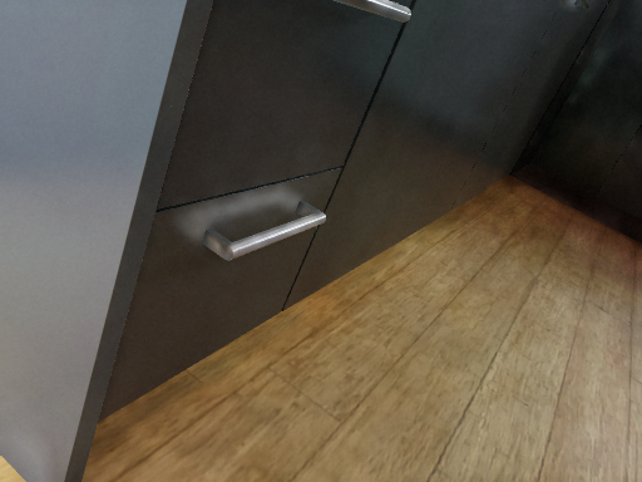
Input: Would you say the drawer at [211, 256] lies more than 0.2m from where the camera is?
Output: Yes.
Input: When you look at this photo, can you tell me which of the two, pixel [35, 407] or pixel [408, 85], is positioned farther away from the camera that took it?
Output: Pixel [408, 85].
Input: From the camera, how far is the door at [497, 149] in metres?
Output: 1.589m.
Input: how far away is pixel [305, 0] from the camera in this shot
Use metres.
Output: 0.438m.
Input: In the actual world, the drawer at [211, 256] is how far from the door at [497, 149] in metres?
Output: 1.250m.
